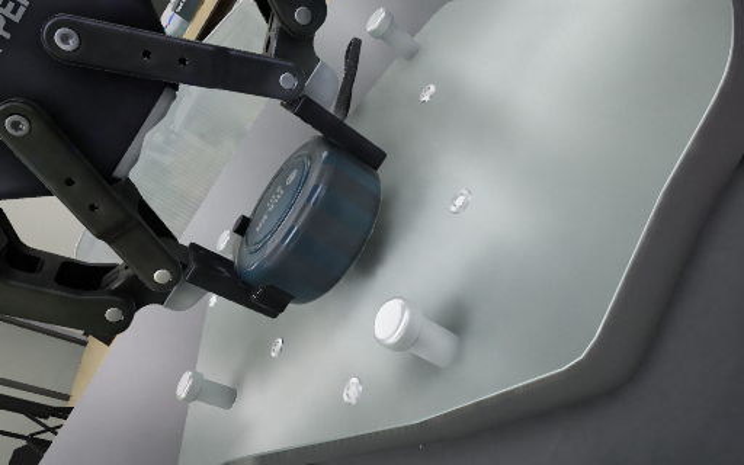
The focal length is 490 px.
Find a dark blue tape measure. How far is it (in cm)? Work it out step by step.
Location: (318, 180)
Endpoints: (250, 297), (361, 161)
Span in the image = √((361 - 250)² + (297 - 161)²) = 176 px
True span ≈ 6.0 cm
Depth = focal length · true span / span in the image = 490 · 6.0 / 176 = 16.7 cm
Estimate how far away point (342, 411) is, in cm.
15.7
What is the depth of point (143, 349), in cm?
46.0
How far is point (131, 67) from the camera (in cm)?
13.1
